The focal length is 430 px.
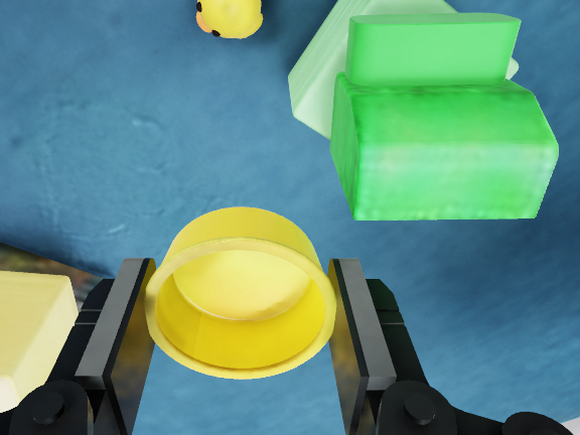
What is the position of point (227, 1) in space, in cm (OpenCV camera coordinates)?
(-3.0, -10.1, 20.1)

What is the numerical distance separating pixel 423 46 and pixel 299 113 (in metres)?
0.06

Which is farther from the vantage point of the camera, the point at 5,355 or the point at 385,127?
the point at 5,355

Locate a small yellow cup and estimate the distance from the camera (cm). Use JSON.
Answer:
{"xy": [256, 285], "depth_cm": 12.1}

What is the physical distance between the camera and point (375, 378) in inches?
3.17

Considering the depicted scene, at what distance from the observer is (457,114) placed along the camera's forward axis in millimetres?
147

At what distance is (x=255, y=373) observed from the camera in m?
0.12

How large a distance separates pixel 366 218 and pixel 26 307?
0.22 m

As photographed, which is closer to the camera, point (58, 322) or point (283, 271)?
point (283, 271)

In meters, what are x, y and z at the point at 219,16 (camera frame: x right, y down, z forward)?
(-0.034, -0.096, 0.205)

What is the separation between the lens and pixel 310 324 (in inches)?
4.53

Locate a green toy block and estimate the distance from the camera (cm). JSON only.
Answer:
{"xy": [389, 143], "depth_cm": 13.9}

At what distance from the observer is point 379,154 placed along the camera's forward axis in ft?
0.45

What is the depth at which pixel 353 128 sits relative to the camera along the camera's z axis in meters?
0.15

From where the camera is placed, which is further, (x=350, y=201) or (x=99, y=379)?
(x=350, y=201)

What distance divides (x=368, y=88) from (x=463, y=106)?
0.107 ft

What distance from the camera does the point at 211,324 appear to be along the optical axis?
0.407ft

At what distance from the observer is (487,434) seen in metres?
0.08
